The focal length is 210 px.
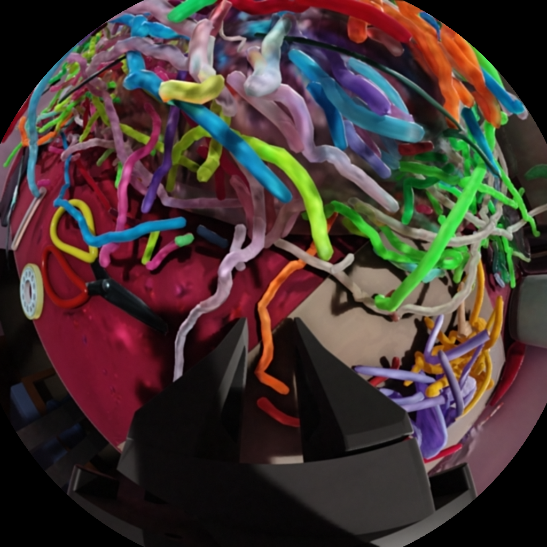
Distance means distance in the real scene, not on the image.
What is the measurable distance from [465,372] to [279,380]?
119 mm

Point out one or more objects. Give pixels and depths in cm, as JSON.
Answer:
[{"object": "orange pipe cleaner", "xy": [281, 389], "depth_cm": 9.8}, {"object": "purple petal", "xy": [466, 383], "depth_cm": 8.1}, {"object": "pale lavender pipe cleaner", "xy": [237, 256], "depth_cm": 7.4}]

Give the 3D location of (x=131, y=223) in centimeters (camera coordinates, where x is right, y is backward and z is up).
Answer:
(-8.7, -10.4, 3.0)

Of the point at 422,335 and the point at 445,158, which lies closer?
the point at 445,158

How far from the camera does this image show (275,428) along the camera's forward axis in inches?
4.39

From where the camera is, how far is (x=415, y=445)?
0.028 metres

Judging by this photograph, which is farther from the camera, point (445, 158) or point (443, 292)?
point (443, 292)

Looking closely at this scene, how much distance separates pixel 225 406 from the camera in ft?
0.263

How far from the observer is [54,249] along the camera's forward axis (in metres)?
0.111

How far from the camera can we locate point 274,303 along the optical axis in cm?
12.0

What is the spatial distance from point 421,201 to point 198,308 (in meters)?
0.149

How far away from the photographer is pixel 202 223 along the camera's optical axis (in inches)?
4.77

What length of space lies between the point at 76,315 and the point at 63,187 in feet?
0.357

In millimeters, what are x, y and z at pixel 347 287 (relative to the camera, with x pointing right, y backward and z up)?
(42, -113, -8)

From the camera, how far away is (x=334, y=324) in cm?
11.6

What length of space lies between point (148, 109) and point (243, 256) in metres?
0.116

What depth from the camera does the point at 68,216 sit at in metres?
0.120

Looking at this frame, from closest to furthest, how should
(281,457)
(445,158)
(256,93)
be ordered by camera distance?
(256,93)
(445,158)
(281,457)
